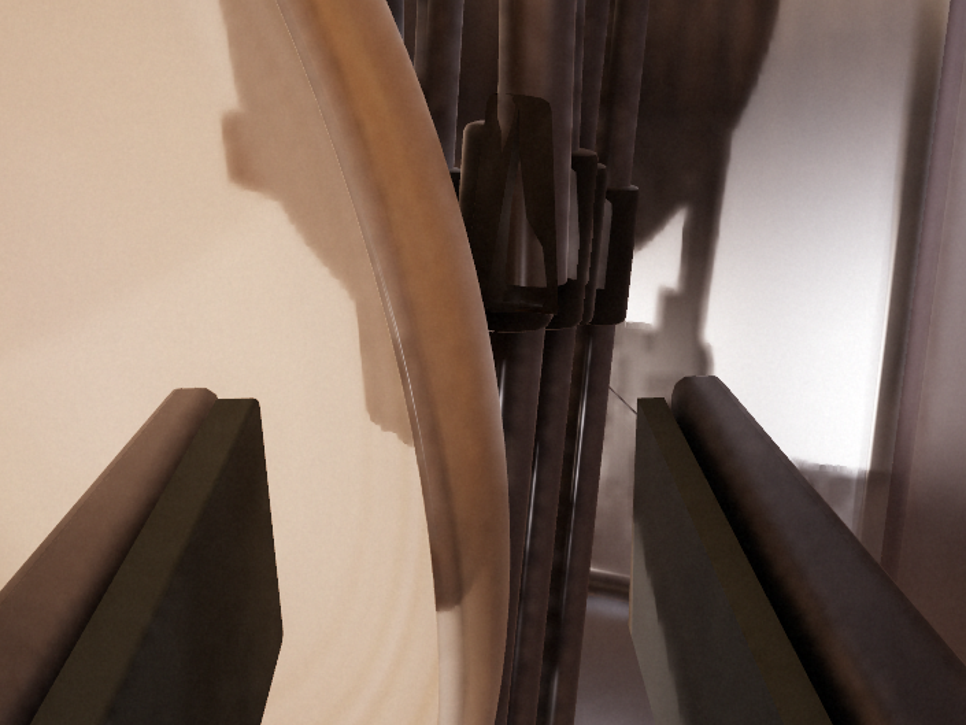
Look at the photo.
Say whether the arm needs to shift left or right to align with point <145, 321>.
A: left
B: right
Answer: A
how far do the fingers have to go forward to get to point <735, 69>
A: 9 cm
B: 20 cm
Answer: B
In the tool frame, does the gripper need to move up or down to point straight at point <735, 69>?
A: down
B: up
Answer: B
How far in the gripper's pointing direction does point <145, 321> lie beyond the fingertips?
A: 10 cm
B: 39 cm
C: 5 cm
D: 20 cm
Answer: C
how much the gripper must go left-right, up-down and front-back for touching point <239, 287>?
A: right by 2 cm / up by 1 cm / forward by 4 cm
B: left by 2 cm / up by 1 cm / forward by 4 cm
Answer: B
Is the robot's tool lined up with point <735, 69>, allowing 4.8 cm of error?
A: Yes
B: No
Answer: B
